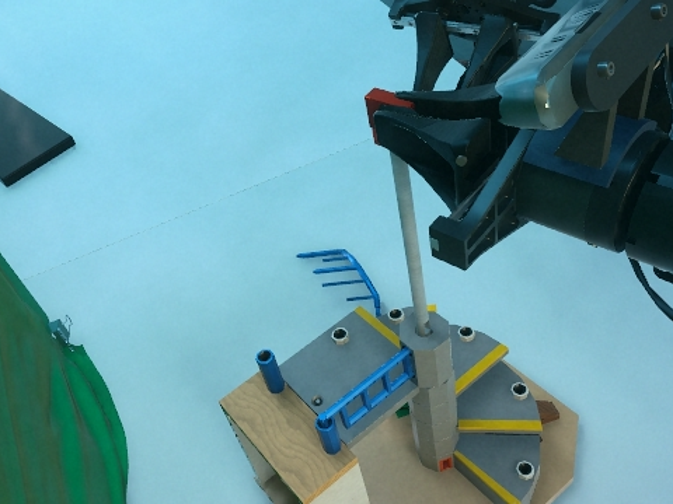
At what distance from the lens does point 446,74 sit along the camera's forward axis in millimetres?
1151

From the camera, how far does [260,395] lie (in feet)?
1.913

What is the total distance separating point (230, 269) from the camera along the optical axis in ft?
3.000

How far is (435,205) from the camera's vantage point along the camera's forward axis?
93.8 cm

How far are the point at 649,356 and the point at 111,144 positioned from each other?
0.880m

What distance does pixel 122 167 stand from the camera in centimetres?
112.1

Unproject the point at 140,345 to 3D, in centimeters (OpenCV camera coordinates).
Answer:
(-24.1, 11.5, 84.6)

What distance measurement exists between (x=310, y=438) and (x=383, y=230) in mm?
420

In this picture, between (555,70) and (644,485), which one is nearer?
(555,70)

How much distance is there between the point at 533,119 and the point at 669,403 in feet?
1.747

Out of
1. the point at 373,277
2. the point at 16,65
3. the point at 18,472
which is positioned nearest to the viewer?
the point at 18,472

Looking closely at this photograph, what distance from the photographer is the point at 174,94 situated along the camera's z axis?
1255mm

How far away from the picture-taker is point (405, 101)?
0.387 m

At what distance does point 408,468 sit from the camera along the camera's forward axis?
2.197 ft

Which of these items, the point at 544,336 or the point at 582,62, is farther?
the point at 544,336

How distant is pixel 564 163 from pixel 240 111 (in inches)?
36.48

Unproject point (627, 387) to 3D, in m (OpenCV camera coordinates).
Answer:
(0.287, 0.134, 0.710)
